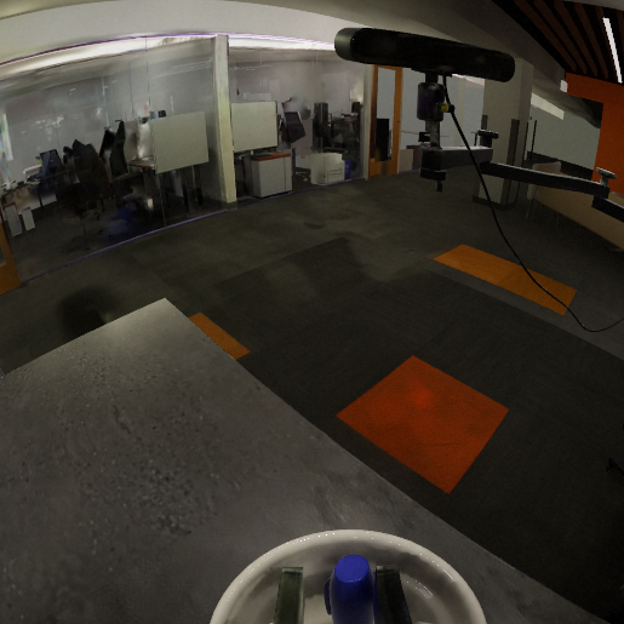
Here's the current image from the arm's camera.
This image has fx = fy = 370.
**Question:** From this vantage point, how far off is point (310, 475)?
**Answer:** 0.298 meters

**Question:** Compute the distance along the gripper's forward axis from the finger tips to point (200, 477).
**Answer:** 0.180 meters

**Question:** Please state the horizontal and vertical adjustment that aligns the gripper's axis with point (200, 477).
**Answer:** left: 0.112 meters, down: 0.067 meters

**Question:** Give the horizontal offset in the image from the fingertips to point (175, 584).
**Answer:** left: 0.114 meters

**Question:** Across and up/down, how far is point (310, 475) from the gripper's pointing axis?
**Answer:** left: 0.015 meters, down: 0.063 meters

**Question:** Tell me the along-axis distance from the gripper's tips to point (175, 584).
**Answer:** 0.090 meters

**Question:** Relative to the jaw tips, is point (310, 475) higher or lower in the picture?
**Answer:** higher

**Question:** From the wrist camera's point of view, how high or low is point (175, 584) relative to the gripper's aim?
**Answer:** down: 0.113 meters

